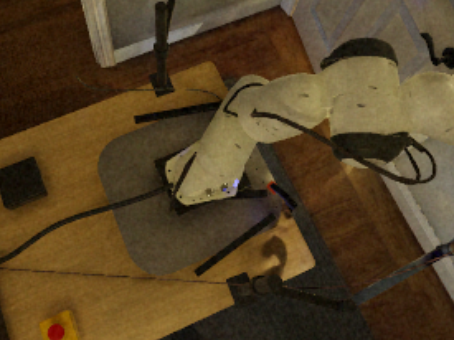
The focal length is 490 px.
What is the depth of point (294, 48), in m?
2.501
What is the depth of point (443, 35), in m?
1.470
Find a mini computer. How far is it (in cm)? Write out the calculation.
Location: (10, 179)
Edge pixels: (0, 191), (42, 175)
Span in the image = √((42 − 0)² + (191 − 175)²) = 45 px
Physical span ≈ 12.1 cm
Depth = focal length × physical span / span in the image = 490 × 12.1 / 45 = 131.8 cm
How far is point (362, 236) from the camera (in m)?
2.152
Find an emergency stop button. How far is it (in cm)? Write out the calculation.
Location: (58, 325)
Edge pixels: (43, 338), (75, 324)
Span in the image = √((75 − 43)² + (338 − 324)²) = 35 px
Physical span ≈ 8.5 cm
Depth = focal length × physical span / span in the image = 490 × 8.5 / 35 = 119.0 cm
